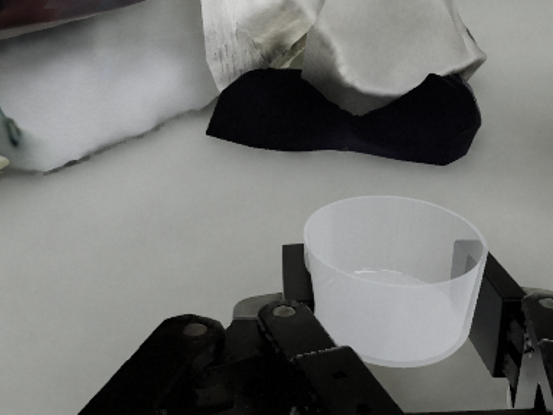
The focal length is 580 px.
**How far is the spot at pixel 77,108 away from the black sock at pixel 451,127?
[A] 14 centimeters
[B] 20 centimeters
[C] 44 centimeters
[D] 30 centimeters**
B

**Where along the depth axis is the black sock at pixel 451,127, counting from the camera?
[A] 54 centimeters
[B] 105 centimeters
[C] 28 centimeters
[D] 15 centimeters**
C

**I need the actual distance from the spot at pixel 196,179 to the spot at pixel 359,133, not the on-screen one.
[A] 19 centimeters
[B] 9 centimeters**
B

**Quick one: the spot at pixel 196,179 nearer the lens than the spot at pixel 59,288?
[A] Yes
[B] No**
B

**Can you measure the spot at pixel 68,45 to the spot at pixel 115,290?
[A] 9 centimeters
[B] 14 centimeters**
B

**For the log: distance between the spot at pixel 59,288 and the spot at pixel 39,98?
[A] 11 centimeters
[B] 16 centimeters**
A

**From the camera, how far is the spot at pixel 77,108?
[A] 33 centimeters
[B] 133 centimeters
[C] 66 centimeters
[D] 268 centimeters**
A

